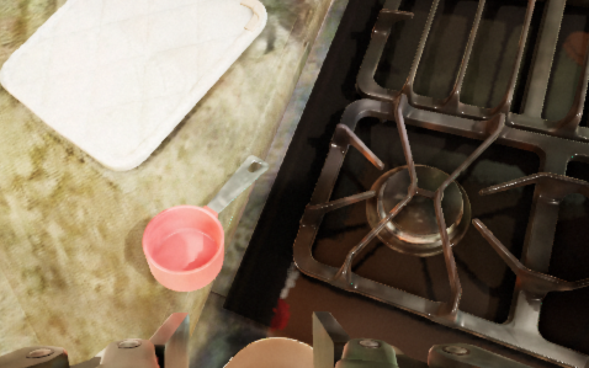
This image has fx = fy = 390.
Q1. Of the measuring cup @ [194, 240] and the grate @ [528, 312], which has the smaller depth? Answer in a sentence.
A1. Of the measuring cup @ [194, 240] and the grate @ [528, 312], nearest the camera position is the measuring cup.

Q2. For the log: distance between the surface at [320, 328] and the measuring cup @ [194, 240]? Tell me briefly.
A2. Straight-line distance, the surface at [320, 328] to the measuring cup @ [194, 240]: 18.1cm.

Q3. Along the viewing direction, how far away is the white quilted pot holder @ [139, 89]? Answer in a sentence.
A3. Along the camera's viewing axis, the white quilted pot holder @ [139, 89] is 34.1cm out.

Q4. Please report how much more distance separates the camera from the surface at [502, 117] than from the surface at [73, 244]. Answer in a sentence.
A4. The extra depth of the surface at [502, 117] over the surface at [73, 244] is 13.7cm.

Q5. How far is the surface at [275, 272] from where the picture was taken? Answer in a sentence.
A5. Looking through the camera, the surface at [275, 272] is about 44.1cm away.

